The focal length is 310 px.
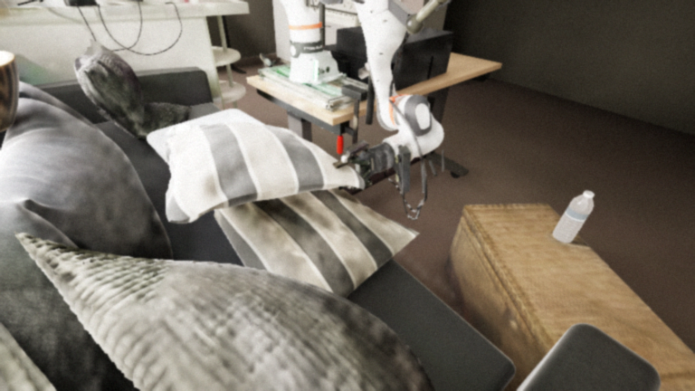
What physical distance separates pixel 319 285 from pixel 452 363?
34.2 cm

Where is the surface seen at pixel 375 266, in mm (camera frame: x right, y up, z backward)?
(73, -188, -811)

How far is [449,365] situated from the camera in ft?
2.230

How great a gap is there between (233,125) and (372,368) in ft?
2.411

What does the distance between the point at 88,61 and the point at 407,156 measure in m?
1.302

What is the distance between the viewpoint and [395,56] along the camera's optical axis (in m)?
1.203

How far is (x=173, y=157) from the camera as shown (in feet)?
2.652

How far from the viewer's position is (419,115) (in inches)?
32.54

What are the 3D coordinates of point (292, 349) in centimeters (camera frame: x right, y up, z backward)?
(-5.7, -16.1, -32.1)

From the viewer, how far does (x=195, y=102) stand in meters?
1.865

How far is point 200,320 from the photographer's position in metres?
0.313

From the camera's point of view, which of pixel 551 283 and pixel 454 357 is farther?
pixel 551 283

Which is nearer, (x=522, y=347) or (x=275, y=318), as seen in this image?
(x=275, y=318)

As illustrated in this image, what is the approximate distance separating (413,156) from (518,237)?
0.559m

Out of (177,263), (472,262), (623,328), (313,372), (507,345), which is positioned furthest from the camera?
(472,262)

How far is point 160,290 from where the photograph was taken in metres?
0.329

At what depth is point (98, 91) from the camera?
111.7cm
